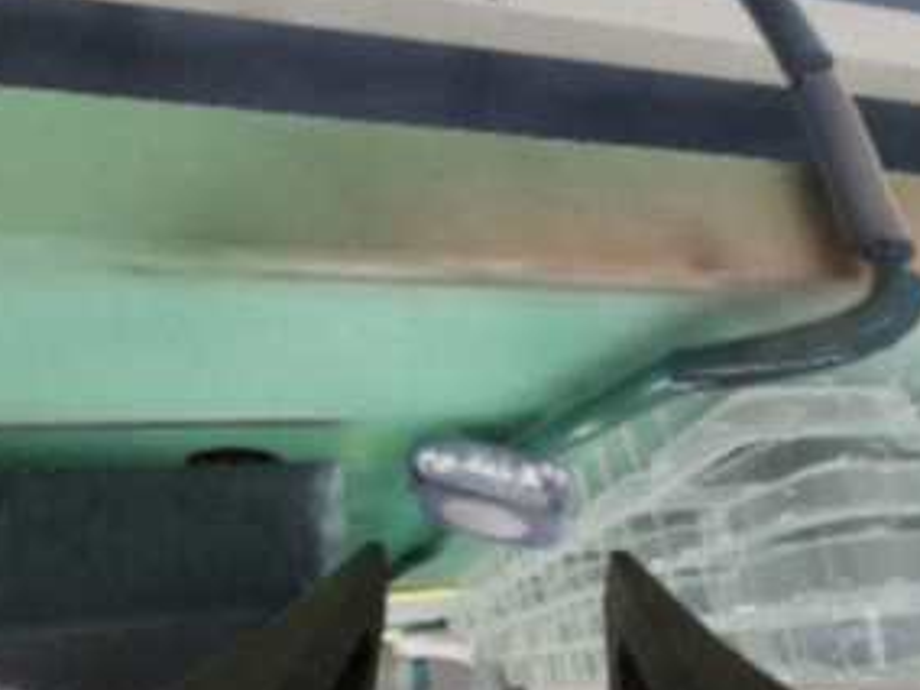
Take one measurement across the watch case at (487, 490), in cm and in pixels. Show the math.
Actual size ≈ 3.7 cm
Edges: (405, 470), (569, 511)
Apparent size = √((569 − 405)² + (511 − 470)²) = 169 px
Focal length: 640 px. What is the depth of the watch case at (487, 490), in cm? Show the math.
Depth = focal length × actual size ÷ apparent size = 640 × 3.7 ÷ 169 = 14.0 cm
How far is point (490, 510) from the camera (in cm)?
14.6
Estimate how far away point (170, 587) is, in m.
0.117
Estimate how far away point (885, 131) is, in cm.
112.8
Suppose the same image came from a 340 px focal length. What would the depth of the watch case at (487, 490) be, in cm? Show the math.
Depth = focal length × actual size ÷ apparent size = 340 × 3.7 ÷ 169 = 7.4 cm
